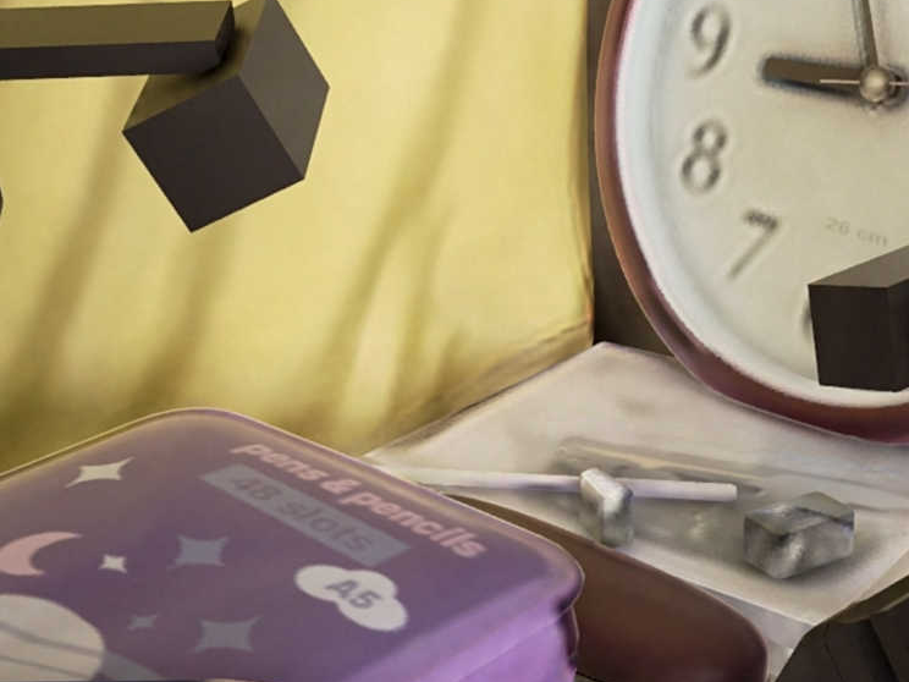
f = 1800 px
1. Ignore everything else; how wide is the small grey block at (797,520)? Answer in cm. Leave out the unit.
2.4
2. What does the small grey block at (797,520) measure lengthwise? Answer in cm. Leave out the unit.
3.7
3. How much distance lies between the grey eraser at (611,523) and the small grey block at (797,520), point to point? Answer in cm. Leave out the unit.
6.0
4. Where along the depth axis is the white pen at (424,477), counting from the camera? Answer in cm. Leave out the unit.
62.8
5. Guess how far the grey eraser at (611,523) is from the lens. Answer in cm. Leave out the unit.
57.8
6. Depth estimate for the small grey block at (797,520), please. Answer in cm. Leave out the unit.
56.2
